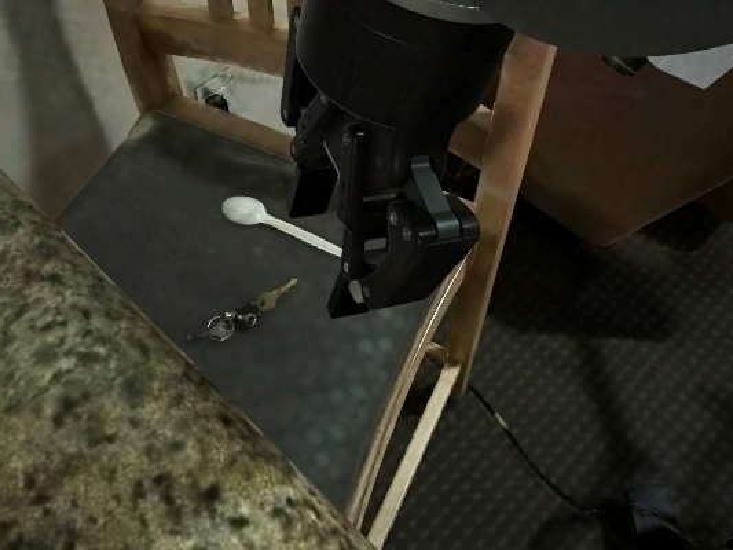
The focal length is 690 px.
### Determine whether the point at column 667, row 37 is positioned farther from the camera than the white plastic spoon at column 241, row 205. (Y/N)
N

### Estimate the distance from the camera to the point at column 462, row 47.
8.5 inches

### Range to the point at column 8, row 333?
10.5 inches

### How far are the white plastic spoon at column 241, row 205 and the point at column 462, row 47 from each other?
20.0 inches

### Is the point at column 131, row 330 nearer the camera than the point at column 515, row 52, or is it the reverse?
the point at column 131, row 330

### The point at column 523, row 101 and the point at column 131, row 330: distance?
16.4 inches

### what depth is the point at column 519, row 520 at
45.1 inches

